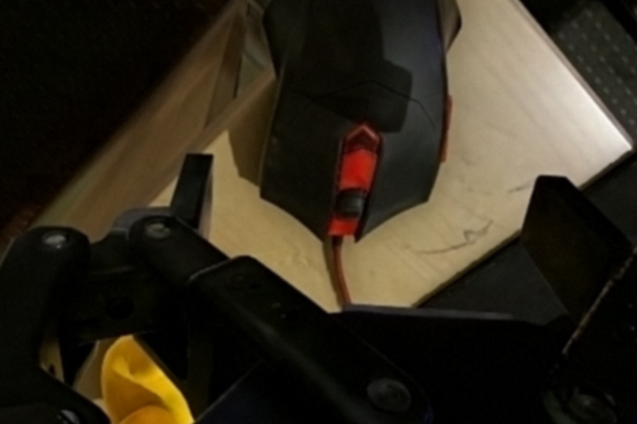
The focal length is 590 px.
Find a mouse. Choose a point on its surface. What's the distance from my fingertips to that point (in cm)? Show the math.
Where the fingertips would meet: at (363, 174), depth ≈ 17.2 cm
Mouse: at (362, 71), depth ≈ 18.6 cm
Ahead = object depth - fingertip depth = 18.6 - 17.2 = 1.4 cm
Right of the fingertips ≈ 0.2 cm
Down from the fingertips ≈ -3.3 cm
Straight-line distance = √(ahead² + right² + down²) = √(1.4² + 0.2² + (-3.3)²) = 3.6 cm
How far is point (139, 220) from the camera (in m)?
0.117
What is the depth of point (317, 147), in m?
0.204
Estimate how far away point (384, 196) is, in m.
0.219
